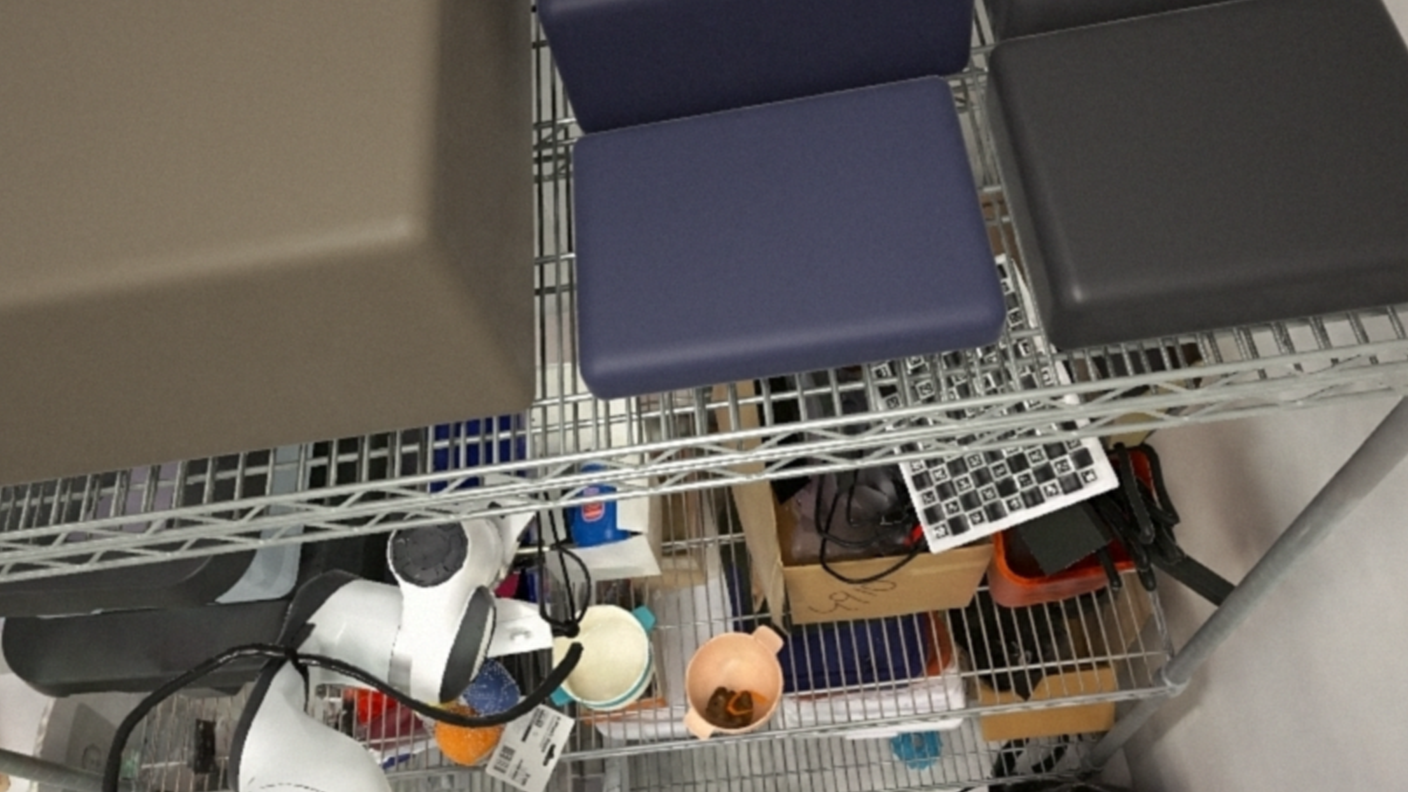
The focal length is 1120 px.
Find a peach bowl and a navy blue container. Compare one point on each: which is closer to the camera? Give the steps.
Peach bowl: pixel (720, 660), depth ≈ 141.8 cm
Navy blue container: pixel (855, 245), depth ≈ 63.2 cm
Compare the depths: 63.2 < 141.8
Closer: navy blue container
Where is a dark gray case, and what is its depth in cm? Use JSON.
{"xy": [1176, 235], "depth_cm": 57.9}
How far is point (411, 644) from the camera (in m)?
0.989
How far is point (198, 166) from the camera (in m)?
0.536
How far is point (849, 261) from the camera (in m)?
0.628
